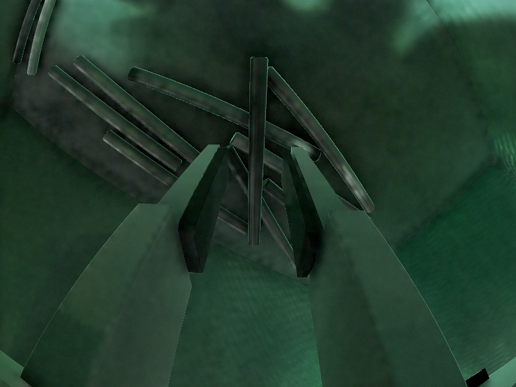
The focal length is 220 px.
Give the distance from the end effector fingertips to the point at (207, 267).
6.8 centimetres
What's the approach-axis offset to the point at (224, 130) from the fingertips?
2.0 centimetres
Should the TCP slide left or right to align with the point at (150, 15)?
left
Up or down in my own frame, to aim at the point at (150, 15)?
up
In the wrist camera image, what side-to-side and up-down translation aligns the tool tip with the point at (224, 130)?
left by 1.4 centimetres, up by 0.8 centimetres
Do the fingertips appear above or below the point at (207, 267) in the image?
above
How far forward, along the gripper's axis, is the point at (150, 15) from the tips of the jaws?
1.5 centimetres
